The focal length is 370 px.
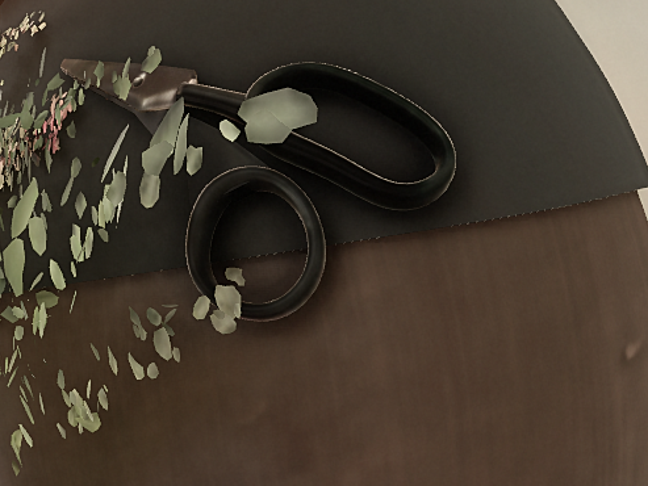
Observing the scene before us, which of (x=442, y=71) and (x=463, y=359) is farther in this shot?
(x=442, y=71)

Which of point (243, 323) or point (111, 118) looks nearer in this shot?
point (243, 323)

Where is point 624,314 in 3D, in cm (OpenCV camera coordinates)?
(9.5, 2.2, 8.8)

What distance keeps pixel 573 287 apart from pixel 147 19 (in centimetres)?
19.8

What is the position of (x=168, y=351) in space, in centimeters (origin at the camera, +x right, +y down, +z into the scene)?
(-3.1, 2.2, 6.8)

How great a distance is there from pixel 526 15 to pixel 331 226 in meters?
0.12

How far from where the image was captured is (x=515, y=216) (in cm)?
10.0

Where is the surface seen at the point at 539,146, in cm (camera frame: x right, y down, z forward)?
(6.9, -3.0, 10.2)

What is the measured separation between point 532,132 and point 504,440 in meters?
0.09

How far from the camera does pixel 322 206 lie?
0.10 metres

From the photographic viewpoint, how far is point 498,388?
8.8 centimetres

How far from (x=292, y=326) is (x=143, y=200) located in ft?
0.17

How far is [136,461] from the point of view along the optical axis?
90mm

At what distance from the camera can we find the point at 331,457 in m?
0.09

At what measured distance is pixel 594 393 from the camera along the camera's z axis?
0.08 metres

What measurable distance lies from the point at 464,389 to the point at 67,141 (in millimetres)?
167

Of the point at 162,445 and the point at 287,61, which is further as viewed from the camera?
the point at 287,61

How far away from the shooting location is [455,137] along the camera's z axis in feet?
0.34

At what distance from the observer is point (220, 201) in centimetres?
10.0

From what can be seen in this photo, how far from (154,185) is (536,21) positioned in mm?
154

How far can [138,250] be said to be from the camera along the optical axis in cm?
10.6
